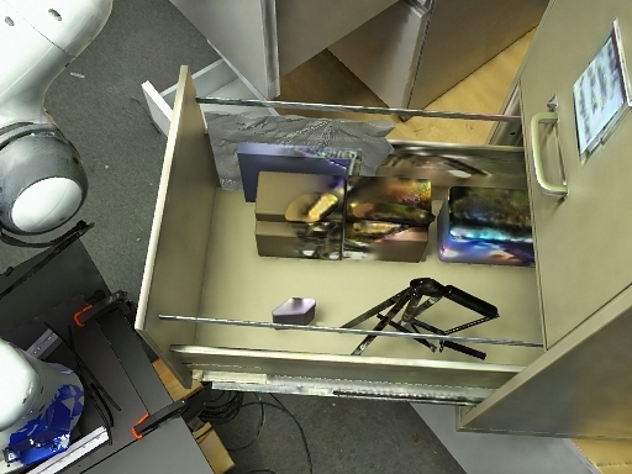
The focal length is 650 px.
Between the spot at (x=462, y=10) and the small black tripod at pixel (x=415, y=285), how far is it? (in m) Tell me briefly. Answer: approx 0.580m
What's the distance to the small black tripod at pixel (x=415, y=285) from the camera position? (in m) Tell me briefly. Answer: About 0.766m from the camera.
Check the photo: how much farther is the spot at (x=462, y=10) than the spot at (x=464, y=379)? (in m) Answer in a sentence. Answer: It's 0.246m farther away.
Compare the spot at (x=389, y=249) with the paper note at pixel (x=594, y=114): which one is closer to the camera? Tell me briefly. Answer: The paper note at pixel (x=594, y=114), it seems.
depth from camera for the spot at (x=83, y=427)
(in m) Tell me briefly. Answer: Roughly 1.150m.
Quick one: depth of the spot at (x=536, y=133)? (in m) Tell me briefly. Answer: Close to 0.659m.
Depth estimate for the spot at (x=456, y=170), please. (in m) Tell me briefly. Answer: Roughly 0.985m from the viewpoint.
